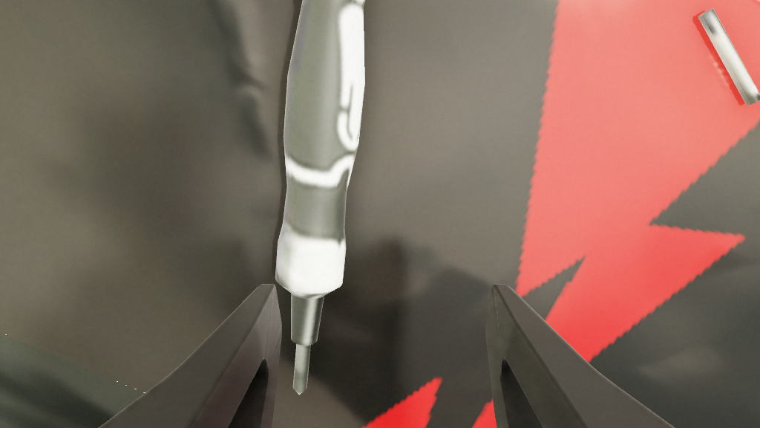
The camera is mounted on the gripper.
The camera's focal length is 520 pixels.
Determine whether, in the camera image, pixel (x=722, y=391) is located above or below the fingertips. Below
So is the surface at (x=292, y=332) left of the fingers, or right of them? Left
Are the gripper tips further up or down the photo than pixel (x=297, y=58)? Down
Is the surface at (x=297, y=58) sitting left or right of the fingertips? Left
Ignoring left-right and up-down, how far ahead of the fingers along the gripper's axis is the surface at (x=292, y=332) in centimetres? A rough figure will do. 3 cm
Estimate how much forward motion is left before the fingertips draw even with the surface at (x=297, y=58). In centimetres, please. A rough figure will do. 5 cm
